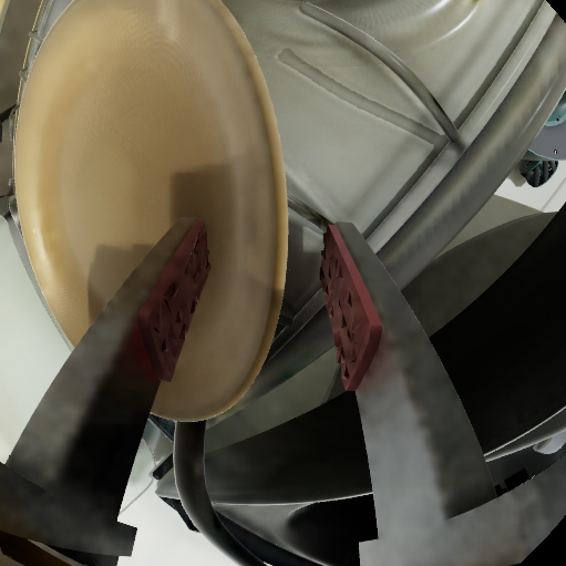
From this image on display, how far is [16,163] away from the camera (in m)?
0.12

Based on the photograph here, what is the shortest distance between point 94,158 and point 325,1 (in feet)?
0.46

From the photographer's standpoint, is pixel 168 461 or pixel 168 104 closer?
pixel 168 104

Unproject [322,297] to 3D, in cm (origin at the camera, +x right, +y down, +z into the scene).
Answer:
(1.7, 0.6, 11.7)

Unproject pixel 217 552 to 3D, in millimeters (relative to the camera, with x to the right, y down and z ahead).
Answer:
(-68, 340, 216)

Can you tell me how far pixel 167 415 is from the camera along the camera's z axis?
12.4cm

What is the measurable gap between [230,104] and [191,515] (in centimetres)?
17.8

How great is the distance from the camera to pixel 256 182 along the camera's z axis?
6.4 cm

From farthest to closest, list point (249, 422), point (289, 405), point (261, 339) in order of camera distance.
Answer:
point (289, 405) → point (249, 422) → point (261, 339)

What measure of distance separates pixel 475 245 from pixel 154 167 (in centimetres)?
26.1

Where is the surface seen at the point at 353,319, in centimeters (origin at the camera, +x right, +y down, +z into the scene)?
(1.2, 0.6, 4.5)

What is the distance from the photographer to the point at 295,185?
11.0 centimetres

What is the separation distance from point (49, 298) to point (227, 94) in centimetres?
21.6

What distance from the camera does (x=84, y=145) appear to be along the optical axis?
0.382 ft

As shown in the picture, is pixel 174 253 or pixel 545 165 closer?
pixel 174 253

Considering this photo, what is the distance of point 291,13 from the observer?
0.07 meters

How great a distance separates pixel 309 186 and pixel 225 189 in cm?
3.8

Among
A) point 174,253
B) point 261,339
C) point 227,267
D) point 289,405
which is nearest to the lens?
point 174,253

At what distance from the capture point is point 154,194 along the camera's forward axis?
106 millimetres

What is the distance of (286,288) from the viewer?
134mm

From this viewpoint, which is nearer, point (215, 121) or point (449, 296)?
point (215, 121)

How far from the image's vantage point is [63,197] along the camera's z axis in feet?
0.48

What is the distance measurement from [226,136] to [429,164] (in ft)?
0.24
